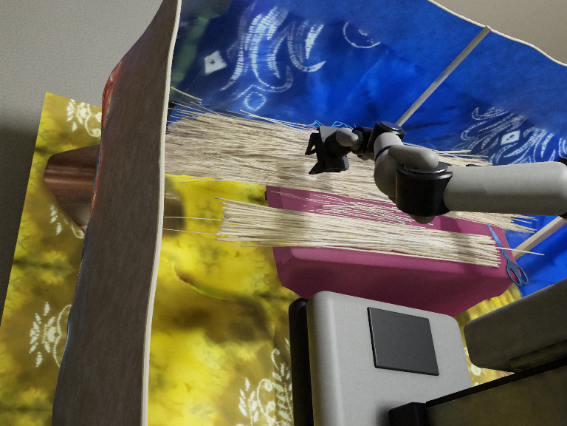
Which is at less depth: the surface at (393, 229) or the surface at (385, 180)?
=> surface at (385, 180)
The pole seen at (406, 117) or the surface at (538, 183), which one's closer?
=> surface at (538, 183)
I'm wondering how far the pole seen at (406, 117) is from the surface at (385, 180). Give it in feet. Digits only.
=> 2.1
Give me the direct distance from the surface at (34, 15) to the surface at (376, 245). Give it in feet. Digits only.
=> 3.7
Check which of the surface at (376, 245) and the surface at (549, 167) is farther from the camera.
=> surface at (376, 245)
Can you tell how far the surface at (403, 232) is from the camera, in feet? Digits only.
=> 4.6
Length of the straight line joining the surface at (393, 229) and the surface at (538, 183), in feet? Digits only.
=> 2.1
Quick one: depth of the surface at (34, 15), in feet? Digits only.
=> 4.9
